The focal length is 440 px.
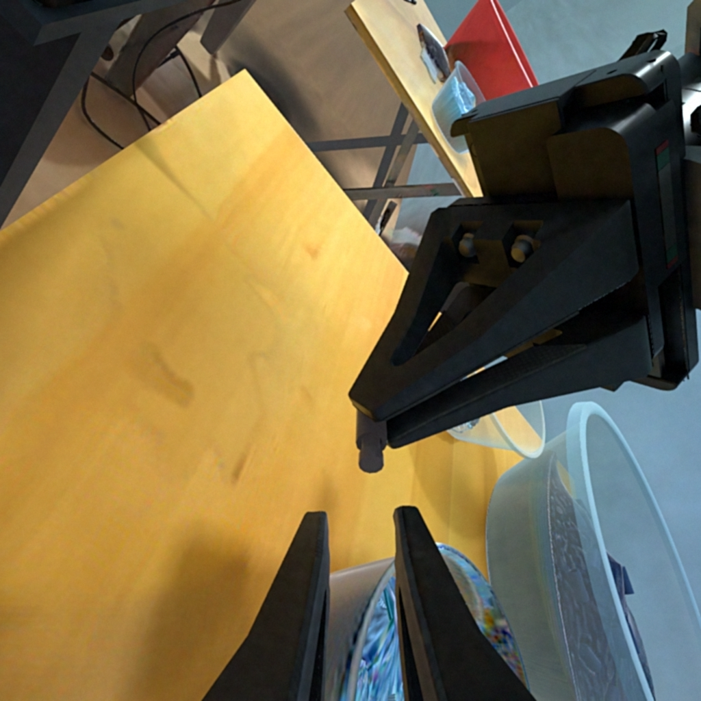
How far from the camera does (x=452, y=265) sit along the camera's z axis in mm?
149

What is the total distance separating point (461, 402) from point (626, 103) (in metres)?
0.083

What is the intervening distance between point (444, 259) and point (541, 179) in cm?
3.7

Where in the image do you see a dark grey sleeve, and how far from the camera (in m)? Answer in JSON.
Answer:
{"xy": [366, 428], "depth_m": 0.117}

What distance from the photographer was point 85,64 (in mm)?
302

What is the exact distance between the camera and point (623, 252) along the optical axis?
0.107 metres

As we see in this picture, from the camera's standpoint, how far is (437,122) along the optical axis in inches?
28.75

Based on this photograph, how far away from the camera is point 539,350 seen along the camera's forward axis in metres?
0.124

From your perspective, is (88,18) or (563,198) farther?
(88,18)

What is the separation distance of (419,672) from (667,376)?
13.2 cm

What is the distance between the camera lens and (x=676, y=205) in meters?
0.113

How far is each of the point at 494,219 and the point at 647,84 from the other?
0.045m

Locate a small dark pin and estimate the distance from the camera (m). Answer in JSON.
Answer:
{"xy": [368, 453], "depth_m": 0.110}

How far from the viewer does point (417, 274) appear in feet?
0.473

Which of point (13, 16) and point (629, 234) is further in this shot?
point (13, 16)

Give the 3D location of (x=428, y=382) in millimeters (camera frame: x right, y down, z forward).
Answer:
(20, 8, 114)

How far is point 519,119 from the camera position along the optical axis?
119 mm

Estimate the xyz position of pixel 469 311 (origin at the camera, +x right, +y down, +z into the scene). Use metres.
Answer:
(0.043, -0.014, 0.159)
